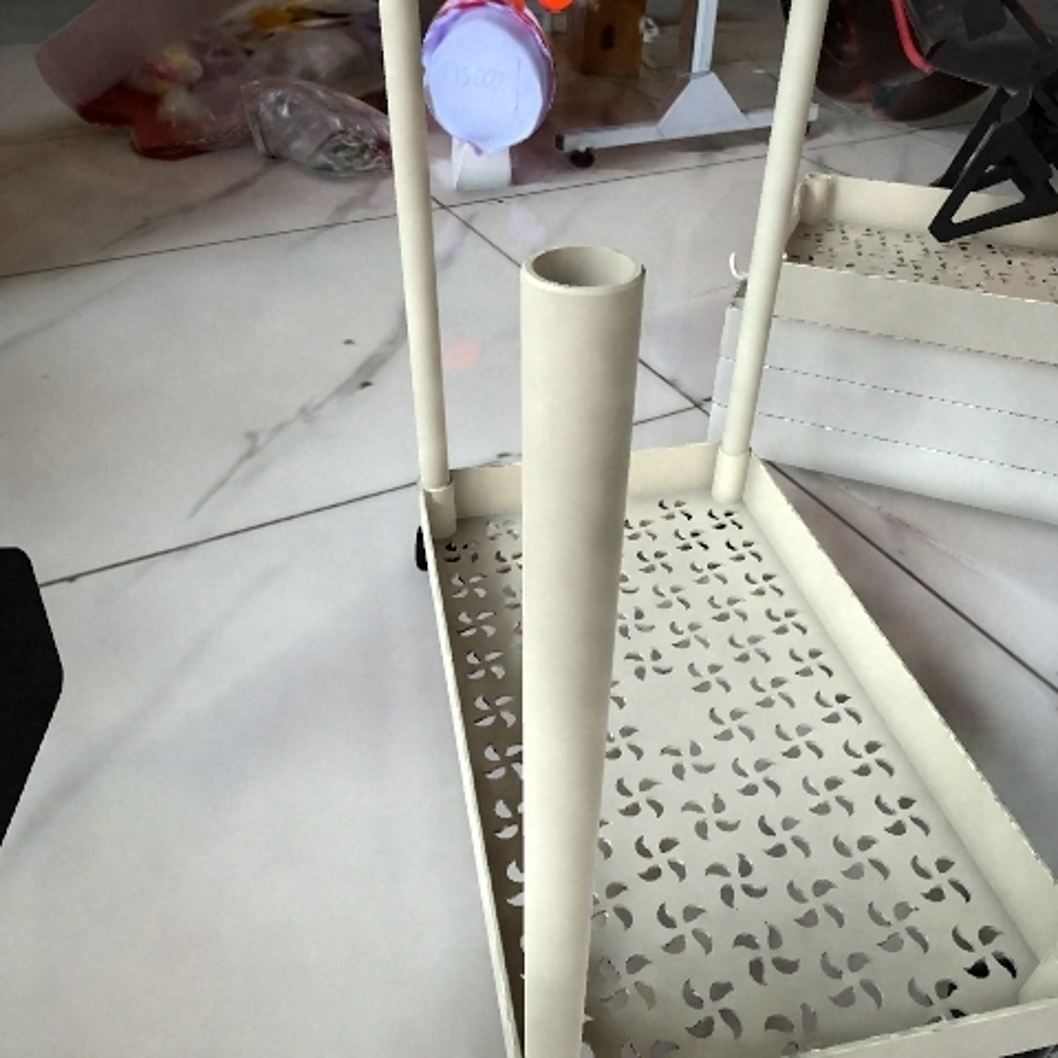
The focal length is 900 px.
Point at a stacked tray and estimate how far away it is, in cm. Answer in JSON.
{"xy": [851, 353], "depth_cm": 56.5}
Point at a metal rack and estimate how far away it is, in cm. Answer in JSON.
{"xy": [684, 115], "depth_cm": 118.2}
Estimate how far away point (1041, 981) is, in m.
0.292
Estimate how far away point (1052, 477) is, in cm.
55.9
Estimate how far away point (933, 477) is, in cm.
59.0
